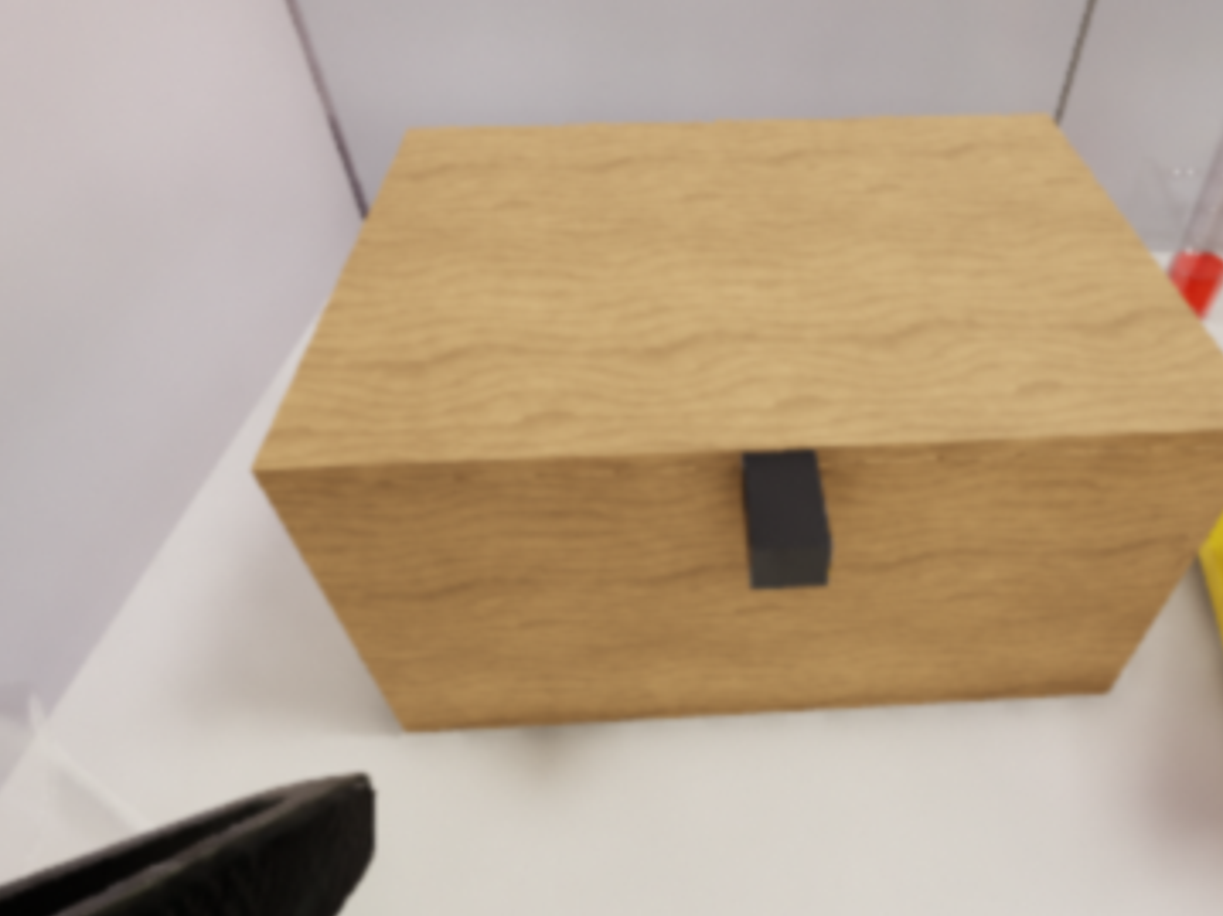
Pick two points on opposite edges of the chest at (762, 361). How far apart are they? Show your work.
Actual span ≈ 21.6 cm
Edges: (757, 119), (770, 711)
Span in the image = √((770 − 757)² + (711 − 119)²) = 592 px
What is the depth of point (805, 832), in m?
0.273
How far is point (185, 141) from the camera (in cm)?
35.8
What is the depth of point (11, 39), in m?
0.276
